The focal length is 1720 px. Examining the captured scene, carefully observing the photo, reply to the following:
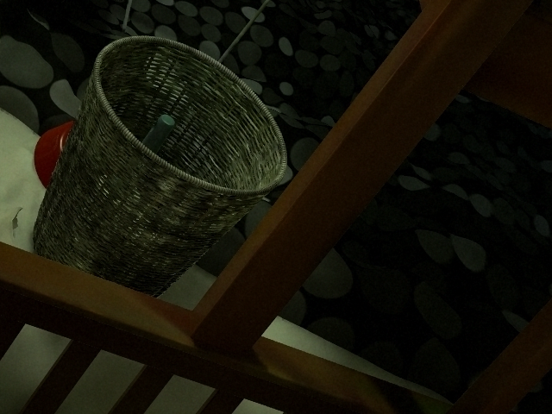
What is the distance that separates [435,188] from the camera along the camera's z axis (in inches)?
112.88

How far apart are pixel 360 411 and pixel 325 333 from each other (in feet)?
1.049

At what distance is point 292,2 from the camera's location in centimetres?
306.7

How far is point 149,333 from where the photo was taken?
6.664 ft

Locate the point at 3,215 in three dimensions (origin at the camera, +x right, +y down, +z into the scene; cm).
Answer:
(-34.7, 1.0, 219.2)

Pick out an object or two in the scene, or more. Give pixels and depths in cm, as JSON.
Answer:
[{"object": "wicker basket", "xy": [87, 169], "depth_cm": 214.0}]

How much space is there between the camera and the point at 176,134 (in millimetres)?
2334

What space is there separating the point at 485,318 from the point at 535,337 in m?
0.547

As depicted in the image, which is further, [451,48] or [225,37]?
[225,37]

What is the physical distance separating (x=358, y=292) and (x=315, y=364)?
0.310 m

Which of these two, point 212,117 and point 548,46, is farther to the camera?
point 212,117

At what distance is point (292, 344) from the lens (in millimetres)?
2411

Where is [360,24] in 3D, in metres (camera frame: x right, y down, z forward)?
(0.155, -0.333, 3.143)

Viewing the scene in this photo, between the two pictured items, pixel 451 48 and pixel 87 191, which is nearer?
pixel 451 48

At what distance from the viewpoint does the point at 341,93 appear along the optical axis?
2.953m

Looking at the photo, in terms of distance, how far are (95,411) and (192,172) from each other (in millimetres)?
360

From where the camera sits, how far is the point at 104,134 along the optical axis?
6.879ft

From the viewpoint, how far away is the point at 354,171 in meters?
1.903
